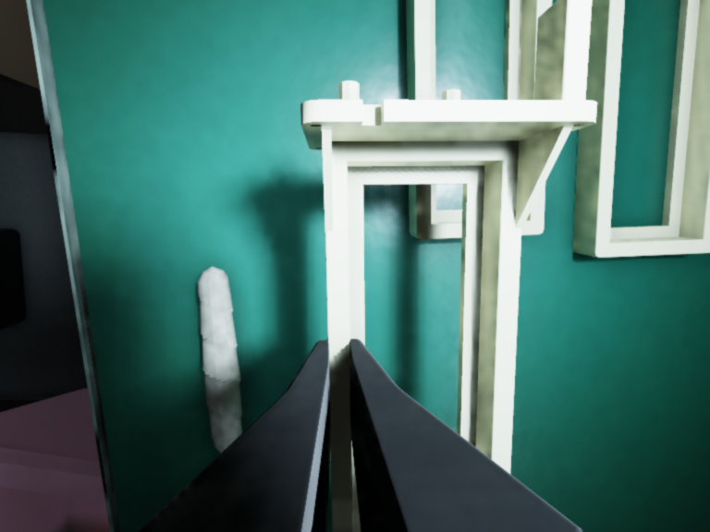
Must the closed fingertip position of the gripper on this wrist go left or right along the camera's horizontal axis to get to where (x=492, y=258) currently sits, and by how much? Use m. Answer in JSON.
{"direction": "right", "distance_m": 0.043}

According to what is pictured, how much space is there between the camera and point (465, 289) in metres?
0.123

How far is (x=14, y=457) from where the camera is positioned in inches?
15.24

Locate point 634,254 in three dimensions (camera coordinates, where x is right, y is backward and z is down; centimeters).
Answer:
(11.5, -17.0, -0.5)

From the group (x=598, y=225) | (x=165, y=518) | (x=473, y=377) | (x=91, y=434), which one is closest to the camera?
(x=165, y=518)

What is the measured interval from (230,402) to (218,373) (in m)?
0.014

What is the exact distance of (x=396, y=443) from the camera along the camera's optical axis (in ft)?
0.200

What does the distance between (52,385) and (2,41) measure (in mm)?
547

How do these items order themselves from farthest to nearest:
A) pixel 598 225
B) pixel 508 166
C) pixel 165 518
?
pixel 598 225 > pixel 508 166 > pixel 165 518

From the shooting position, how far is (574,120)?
81 millimetres

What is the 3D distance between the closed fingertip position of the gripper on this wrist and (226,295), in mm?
74

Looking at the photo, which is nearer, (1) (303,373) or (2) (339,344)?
(1) (303,373)

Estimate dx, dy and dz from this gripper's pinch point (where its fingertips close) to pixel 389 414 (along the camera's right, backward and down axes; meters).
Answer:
(0.010, 0.047, -0.001)

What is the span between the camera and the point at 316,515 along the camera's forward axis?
8.8 cm

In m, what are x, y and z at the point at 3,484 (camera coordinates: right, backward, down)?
(-0.326, -0.381, 0.203)

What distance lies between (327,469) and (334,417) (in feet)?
0.061

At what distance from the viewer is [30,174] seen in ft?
2.190

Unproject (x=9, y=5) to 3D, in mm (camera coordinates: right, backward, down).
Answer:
(-400, -476, -302)

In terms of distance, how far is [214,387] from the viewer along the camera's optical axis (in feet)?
0.568

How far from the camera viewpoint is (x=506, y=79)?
0.558 feet

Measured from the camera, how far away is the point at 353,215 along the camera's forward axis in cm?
11.8

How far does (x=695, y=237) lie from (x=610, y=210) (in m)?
0.043

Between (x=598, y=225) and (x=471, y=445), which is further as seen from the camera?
(x=598, y=225)

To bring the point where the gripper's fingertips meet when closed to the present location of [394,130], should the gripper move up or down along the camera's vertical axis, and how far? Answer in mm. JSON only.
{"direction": "up", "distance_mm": 55}

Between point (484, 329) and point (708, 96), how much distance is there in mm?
143

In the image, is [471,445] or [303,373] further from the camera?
[303,373]

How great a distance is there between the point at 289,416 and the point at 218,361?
113 mm
